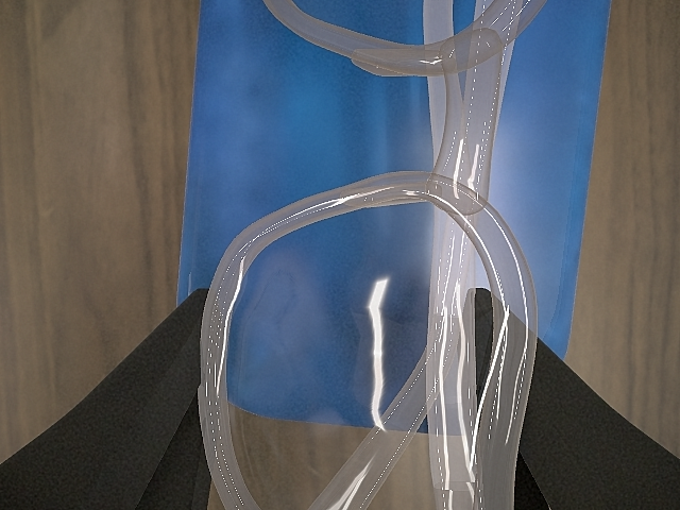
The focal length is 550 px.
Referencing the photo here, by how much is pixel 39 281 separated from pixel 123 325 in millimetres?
33

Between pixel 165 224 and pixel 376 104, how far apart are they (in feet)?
0.348

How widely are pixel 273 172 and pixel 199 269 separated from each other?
2.5 centimetres

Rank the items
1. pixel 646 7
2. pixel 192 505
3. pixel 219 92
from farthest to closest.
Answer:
1. pixel 646 7
2. pixel 219 92
3. pixel 192 505

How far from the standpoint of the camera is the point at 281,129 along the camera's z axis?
0.110 metres

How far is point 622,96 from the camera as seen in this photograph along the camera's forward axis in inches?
7.24

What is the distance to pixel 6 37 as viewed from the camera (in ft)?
0.607

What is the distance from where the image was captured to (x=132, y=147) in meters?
0.187

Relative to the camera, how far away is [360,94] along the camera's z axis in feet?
0.358

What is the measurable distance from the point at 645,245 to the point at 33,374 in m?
0.217

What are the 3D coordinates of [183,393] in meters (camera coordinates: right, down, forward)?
(-0.020, 0.018, 0.070)

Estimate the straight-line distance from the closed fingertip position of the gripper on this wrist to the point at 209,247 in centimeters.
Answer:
3.5

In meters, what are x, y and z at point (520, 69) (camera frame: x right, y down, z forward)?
(0.036, -0.037, 0.109)

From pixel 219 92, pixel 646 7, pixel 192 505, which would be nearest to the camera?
pixel 192 505

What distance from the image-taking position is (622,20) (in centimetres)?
18.2

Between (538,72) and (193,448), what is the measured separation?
0.304 ft

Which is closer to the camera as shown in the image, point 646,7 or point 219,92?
point 219,92

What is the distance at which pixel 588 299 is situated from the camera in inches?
7.44

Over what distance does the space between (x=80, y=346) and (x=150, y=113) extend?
3.34 inches

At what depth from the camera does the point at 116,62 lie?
7.29 inches

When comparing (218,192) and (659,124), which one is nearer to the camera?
(218,192)

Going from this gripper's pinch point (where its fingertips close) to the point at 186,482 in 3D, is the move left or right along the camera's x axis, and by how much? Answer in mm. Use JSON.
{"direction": "left", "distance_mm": 22}

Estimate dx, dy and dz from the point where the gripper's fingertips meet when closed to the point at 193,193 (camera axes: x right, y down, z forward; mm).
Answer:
(-30, -22, 19)

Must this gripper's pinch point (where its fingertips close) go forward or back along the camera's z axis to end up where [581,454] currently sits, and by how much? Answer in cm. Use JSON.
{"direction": "back", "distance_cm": 4.1}

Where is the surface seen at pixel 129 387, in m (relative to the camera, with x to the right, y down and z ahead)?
(-0.023, 0.015, 0.060)

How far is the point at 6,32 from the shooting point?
0.185 metres

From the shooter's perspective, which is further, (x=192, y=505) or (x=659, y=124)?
(x=659, y=124)
